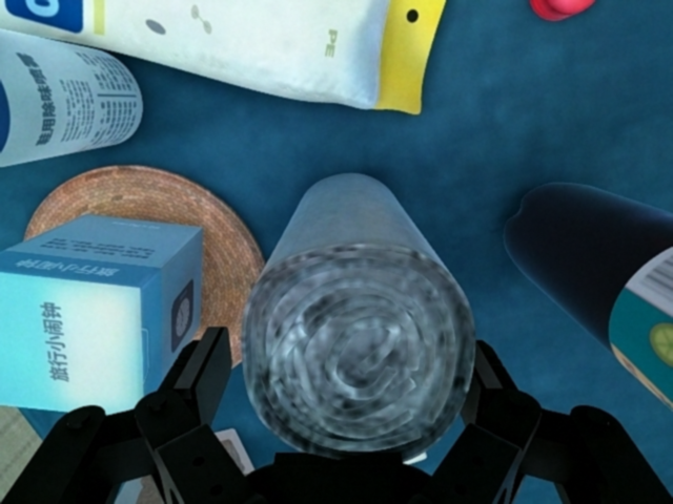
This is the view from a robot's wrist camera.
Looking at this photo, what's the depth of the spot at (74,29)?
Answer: I'd estimate 17.2 cm.
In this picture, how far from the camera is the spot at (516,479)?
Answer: It's 11.0 cm away.
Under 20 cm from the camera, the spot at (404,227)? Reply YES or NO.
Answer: YES
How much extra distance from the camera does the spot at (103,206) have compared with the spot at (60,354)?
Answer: 6.2 cm farther.
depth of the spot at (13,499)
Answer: Its depth is about 8.4 cm.
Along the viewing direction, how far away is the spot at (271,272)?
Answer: Roughly 10.8 cm.
